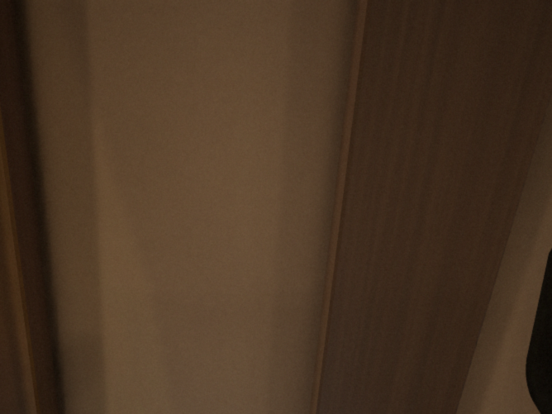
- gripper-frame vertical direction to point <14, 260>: down
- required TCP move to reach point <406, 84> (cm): right 3.8; up 1.6; forward 7.1
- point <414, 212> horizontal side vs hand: right
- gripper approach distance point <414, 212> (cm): 7.7
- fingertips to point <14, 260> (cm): 11.0
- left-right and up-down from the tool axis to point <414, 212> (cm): right 4.5; down 1.9
